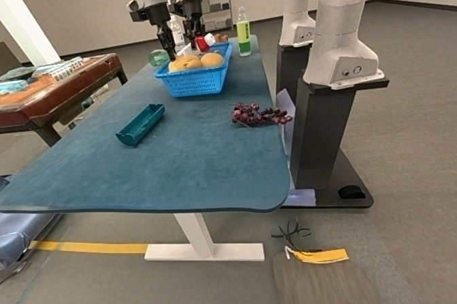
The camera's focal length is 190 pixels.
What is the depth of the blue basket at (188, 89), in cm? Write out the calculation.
Physical size ≈ 26.0 cm
Edge pixels: (153, 73), (227, 67)
Apparent size = √((227 − 153)² + (73 − 67)²) = 74 px
Depth = focal length × physical size ÷ apparent size = 190 × 26.0 ÷ 74 = 66.8 cm
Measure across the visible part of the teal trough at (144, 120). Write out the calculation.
Physical size ≈ 17.7 cm
Edge pixels: (121, 142), (163, 104)
Apparent size = √((163 − 121)² + (142 − 104)²) = 57 px
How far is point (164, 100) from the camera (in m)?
0.75
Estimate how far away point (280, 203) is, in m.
0.34
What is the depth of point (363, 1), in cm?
48.2
